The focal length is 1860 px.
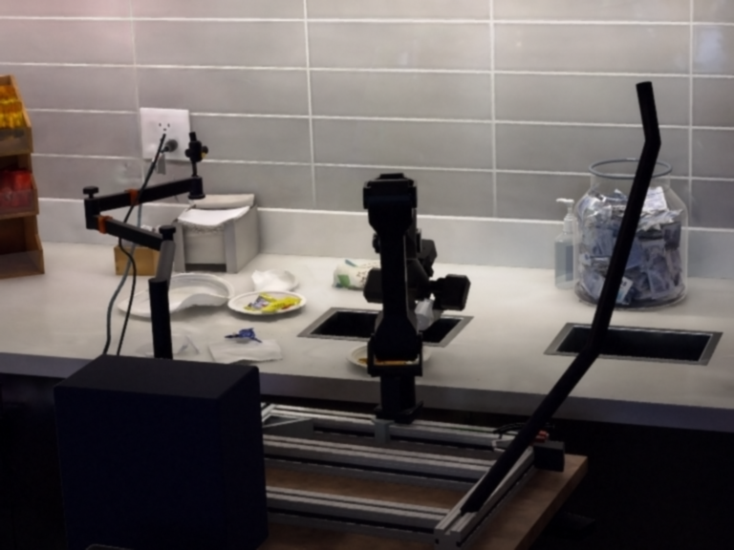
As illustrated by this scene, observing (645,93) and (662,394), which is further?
(662,394)

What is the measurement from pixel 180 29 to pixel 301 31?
278 mm

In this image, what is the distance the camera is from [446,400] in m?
3.162

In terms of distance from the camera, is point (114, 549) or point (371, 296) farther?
point (371, 296)

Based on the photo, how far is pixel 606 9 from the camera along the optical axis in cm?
365.7

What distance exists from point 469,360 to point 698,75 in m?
0.794

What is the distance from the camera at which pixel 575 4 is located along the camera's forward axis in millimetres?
3674

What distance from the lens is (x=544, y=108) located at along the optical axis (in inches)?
147.81

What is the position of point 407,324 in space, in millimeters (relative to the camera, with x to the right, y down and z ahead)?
(65, 79, 2978)

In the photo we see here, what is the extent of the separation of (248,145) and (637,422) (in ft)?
4.198

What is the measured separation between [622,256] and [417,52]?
51.92 inches

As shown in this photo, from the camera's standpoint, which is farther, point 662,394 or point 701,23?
point 701,23

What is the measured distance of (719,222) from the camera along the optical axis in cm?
369.8

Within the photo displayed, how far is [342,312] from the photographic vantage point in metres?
3.600

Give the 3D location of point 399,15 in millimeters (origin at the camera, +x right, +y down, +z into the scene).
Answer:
(67, -530, 3802)

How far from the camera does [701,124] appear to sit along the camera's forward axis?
3.657 metres

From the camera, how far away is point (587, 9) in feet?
12.038
